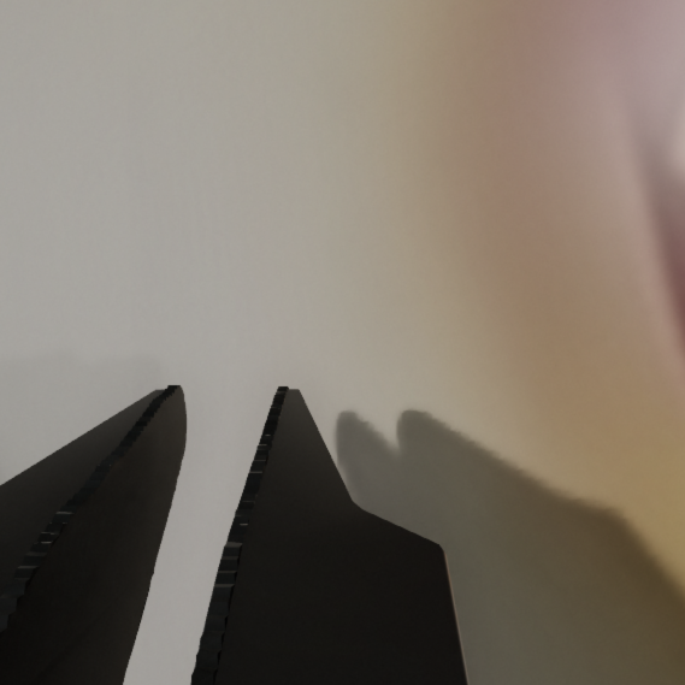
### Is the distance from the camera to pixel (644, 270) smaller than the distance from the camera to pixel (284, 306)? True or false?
True

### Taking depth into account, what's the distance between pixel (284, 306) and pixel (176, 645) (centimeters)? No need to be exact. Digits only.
7

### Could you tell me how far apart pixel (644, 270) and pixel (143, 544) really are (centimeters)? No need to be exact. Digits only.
6

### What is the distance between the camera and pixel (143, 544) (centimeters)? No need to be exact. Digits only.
6

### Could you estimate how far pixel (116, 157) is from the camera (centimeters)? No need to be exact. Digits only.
12

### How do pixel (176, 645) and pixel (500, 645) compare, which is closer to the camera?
pixel (500, 645)

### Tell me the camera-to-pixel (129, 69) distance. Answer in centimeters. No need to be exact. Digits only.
12

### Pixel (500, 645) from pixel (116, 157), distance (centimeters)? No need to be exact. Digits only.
10

